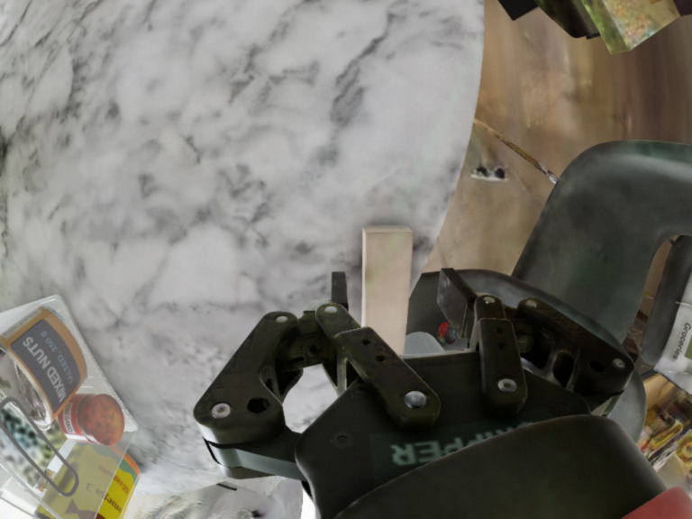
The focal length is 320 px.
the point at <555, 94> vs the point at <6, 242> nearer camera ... The point at <6, 242>
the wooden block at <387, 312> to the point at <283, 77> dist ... 0.14 m
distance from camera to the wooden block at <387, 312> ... 0.17 m
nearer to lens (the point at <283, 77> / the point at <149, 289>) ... The point at <283, 77>
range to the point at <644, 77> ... 0.77 m
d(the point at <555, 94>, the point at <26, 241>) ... 1.27 m
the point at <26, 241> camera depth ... 0.16 m
